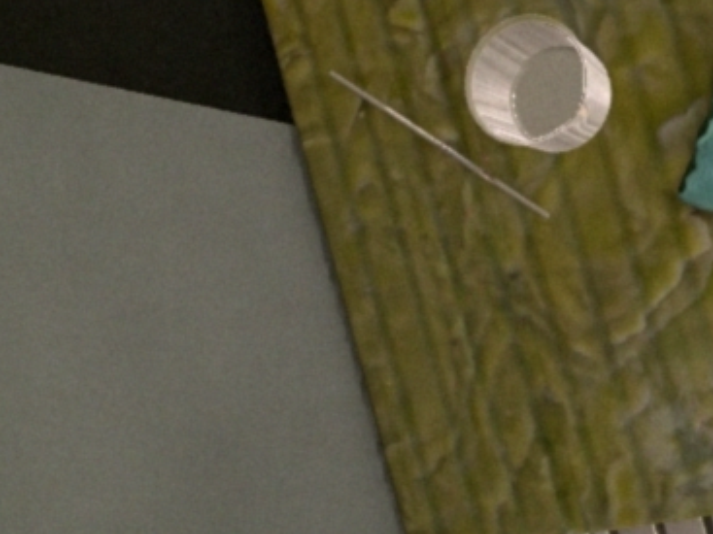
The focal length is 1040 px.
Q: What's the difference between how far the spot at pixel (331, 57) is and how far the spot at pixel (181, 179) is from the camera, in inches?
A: The camera's distance to the spot at pixel (331, 57) is greater than its distance to the spot at pixel (181, 179) by 6.9 inches.
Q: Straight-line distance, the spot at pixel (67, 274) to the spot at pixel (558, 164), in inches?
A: Between the spot at pixel (67, 274) and the spot at pixel (558, 164), the distance is 17.5 inches.
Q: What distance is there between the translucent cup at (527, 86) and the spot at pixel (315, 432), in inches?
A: From the translucent cup at (527, 86) to the spot at pixel (315, 432) it is 13.8 inches.
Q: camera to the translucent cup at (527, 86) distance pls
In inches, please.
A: Measured from the camera, the translucent cup at (527, 86) is 35.7 inches away.
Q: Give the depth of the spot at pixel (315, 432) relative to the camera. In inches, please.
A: The spot at pixel (315, 432) sits 34.8 inches from the camera.
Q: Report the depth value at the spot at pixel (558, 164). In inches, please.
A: As far as I can tell, the spot at pixel (558, 164) is 35.5 inches from the camera.
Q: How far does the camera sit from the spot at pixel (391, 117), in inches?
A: The camera is separated from the spot at pixel (391, 117) by 37.9 inches.
